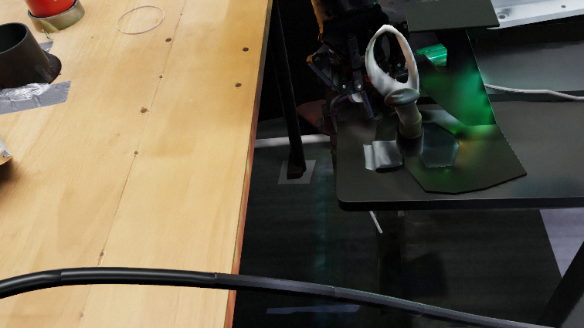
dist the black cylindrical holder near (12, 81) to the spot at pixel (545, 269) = 133 centimeters
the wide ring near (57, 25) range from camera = 84 centimeters
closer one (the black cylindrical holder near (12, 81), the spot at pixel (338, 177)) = the spot at pixel (338, 177)
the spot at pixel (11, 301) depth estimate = 51 centimeters
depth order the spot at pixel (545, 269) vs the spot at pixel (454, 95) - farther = the spot at pixel (545, 269)
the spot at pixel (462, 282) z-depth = 136 centimeters
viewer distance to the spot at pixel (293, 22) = 154 centimeters
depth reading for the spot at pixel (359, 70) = 60 centimeters
